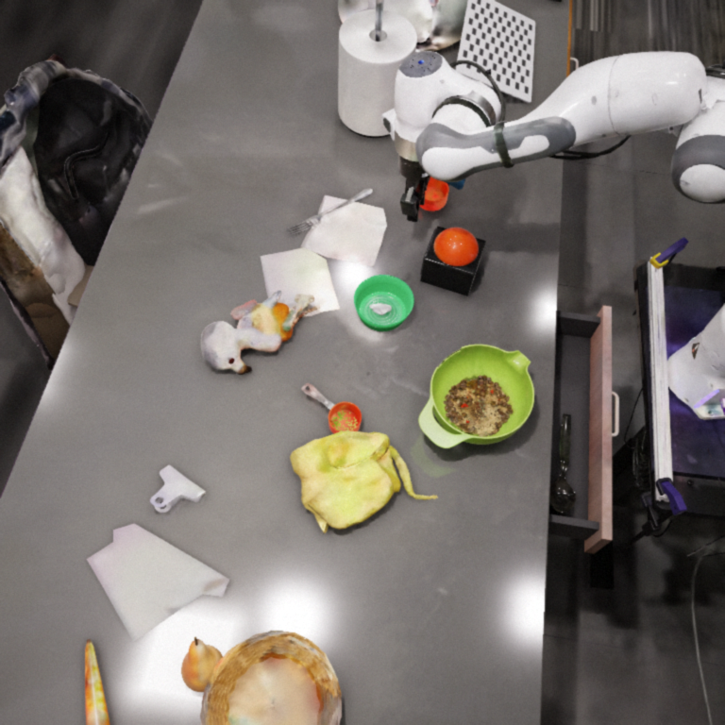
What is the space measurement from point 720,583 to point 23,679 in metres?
1.893

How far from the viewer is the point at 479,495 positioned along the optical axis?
1.298 m

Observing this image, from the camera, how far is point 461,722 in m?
1.126

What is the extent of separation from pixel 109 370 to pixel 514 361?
77.3cm

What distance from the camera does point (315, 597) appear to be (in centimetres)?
120.7

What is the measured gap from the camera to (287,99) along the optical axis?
1744 millimetres

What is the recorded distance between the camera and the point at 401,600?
120.9cm

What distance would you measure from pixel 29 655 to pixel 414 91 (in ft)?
3.591

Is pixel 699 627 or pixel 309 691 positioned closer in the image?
pixel 309 691

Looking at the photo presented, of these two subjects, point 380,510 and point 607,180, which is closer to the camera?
point 380,510

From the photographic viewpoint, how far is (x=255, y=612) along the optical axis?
1.193m

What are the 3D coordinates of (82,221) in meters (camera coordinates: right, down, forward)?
(-0.625, -0.315, 1.611)

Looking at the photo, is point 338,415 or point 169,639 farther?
point 338,415

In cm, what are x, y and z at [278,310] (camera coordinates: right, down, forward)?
(-16.5, -10.2, 141.0)

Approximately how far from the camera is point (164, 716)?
43.99 inches

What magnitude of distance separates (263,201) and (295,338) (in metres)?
0.357

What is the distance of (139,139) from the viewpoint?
166.6cm
